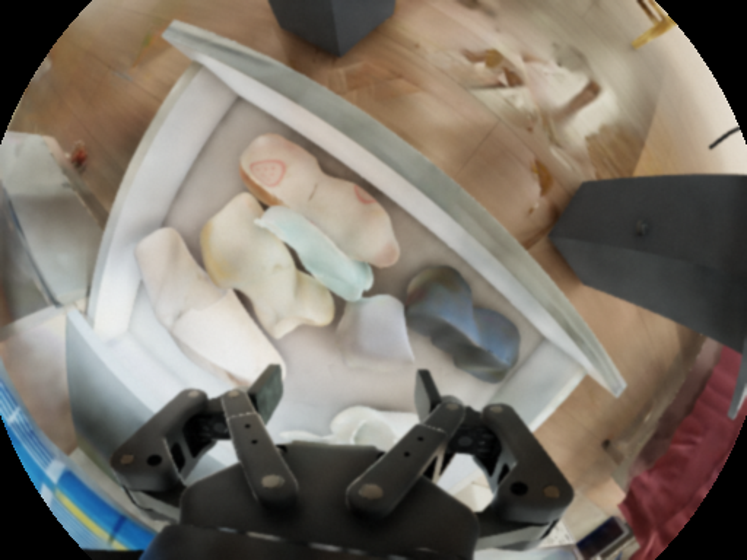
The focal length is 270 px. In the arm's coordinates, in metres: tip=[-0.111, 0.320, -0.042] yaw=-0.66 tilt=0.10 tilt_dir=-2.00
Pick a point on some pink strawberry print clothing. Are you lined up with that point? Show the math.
Pink strawberry print clothing: at (283, 183)
Where the gripper would land: (352, 337)
Offset right in the image ≈ -0.057 m
Offset up in the image ≈ 0.119 m
Image right, in the arm's axes = (cos(yaw), sin(yaw)) = (cos(-0.66), sin(-0.66)) = (0.790, -0.613)
Image up, in the arm's axes = (-sin(yaw), cos(yaw)) = (0.613, 0.790)
Move = offset right * image right + offset up * image up = -0.057 * (0.790, -0.613) + 0.119 * (0.613, 0.790) = (0.028, 0.129) m
Target = tip + move = (-0.111, 0.320) + (0.028, 0.129) = (-0.083, 0.449) m
Length of the move = sqrt(0.028^2 + 0.129^2) = 0.132 m
Lined up (within 0.02 m)? 0.132 >= 0.02, so no
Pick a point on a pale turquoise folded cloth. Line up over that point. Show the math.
Pale turquoise folded cloth: at (336, 277)
Where the gripper would land: (352, 337)
Offset right in the image ≈ -0.012 m
Offset up in the image ≈ 0.050 m
Image right, in the arm's axes = (cos(yaw), sin(yaw)) = (cos(-0.66), sin(-0.66)) = (0.790, -0.613)
Image up, in the arm's axes = (-sin(yaw), cos(yaw)) = (0.613, 0.790)
Move = offset right * image right + offset up * image up = -0.012 * (0.790, -0.613) + 0.050 * (0.613, 0.790) = (0.021, 0.047) m
Target = tip + move = (-0.111, 0.320) + (0.021, 0.047) = (-0.090, 0.367) m
Length of the move = sqrt(0.021^2 + 0.047^2) = 0.051 m
Lined up before the move (within 0.02 m)? 0.051 >= 0.02, so no
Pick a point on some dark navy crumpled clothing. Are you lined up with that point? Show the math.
Dark navy crumpled clothing: at (441, 290)
Where the gripper would land: (352, 337)
Offset right in the image ≈ 0.068 m
Offset up in the image ≈ 0.039 m
Image right, in the arm's axes = (cos(yaw), sin(yaw)) = (cos(-0.66), sin(-0.66)) = (0.790, -0.613)
Image up, in the arm's axes = (-sin(yaw), cos(yaw)) = (0.613, 0.790)
Move = offset right * image right + offset up * image up = 0.068 * (0.790, -0.613) + 0.039 * (0.613, 0.790) = (0.078, -0.011) m
Target = tip + move = (-0.111, 0.320) + (0.078, -0.011) = (-0.033, 0.309) m
Length of the move = sqrt(0.078^2 + (-0.011)^2) = 0.079 m
Lined up (within 0.02 m)? 0.079 >= 0.02, so no
